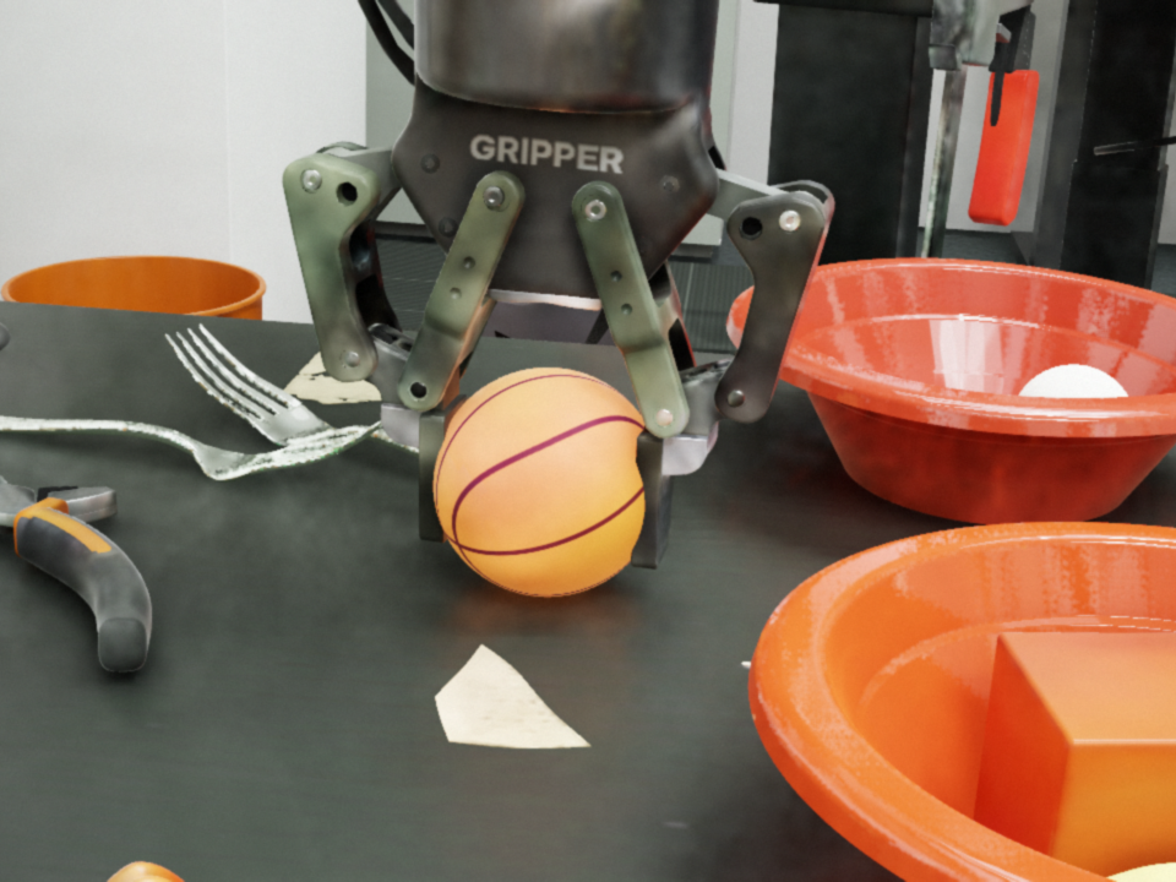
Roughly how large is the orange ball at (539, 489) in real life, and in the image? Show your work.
Actual span ≈ 6.1 cm
Edge pixels: (539, 367), (539, 596)
Span in the image = 596 - 367 = 229 px
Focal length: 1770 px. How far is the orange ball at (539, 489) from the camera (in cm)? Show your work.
Distance = focal length · actual span / span in the image = 1770 · 6.1 / 229 = 47.1 cm
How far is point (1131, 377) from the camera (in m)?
0.611
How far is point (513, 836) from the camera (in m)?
0.372
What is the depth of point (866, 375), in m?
0.516
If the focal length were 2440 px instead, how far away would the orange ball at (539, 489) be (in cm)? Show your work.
Distance = focal length · actual span / span in the image = 2440 · 6.1 / 229 = 65.0 cm
